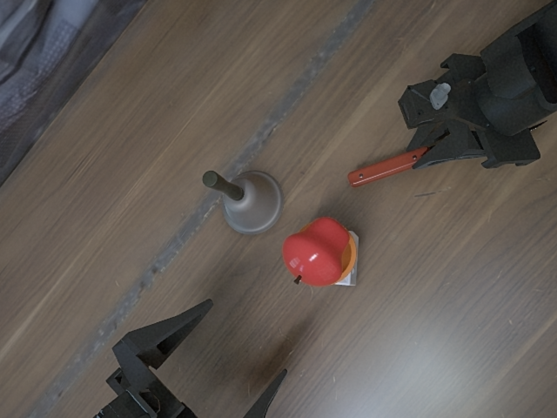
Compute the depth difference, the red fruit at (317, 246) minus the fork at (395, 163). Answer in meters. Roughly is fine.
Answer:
-0.09
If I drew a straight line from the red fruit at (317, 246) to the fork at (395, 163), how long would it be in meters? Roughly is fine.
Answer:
0.15
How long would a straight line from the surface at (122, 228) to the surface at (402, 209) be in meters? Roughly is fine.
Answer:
0.35
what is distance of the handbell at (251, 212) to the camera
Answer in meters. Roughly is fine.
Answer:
0.51
